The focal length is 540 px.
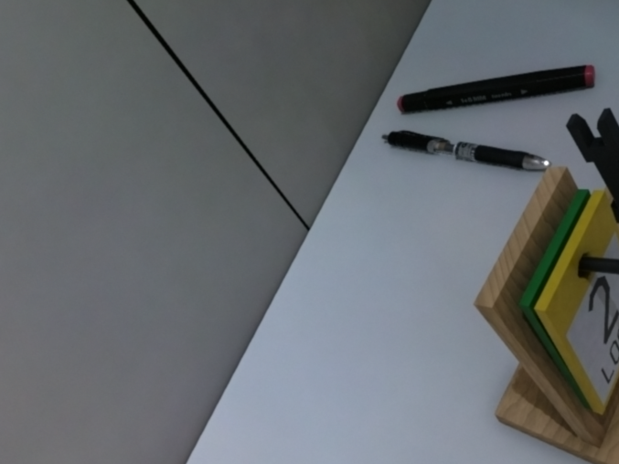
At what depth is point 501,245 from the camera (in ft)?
1.115

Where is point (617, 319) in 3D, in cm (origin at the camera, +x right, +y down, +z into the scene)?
(12.5, 3.5, 21.2)

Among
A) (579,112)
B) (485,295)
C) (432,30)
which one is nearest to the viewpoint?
(485,295)

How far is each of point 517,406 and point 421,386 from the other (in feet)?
0.193

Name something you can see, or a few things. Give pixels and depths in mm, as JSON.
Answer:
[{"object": "black marker pen", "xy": [451, 92], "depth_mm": 440}, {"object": "yellow card", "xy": [594, 307], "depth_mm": 197}]

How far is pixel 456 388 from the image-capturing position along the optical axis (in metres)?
0.294

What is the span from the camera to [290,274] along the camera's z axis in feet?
1.377

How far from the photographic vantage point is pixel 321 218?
0.444m

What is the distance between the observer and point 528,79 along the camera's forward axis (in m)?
0.404

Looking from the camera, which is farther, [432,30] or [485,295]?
[432,30]

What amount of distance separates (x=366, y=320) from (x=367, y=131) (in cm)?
20.2

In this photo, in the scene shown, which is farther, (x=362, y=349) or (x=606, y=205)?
(x=362, y=349)

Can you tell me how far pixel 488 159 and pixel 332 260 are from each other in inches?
5.33

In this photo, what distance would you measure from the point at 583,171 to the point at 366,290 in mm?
162

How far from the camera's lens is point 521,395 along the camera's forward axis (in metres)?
0.262

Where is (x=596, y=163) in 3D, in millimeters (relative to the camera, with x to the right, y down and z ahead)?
(121, -29, 225)

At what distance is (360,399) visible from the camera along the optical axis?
1.046ft

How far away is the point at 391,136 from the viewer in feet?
1.473
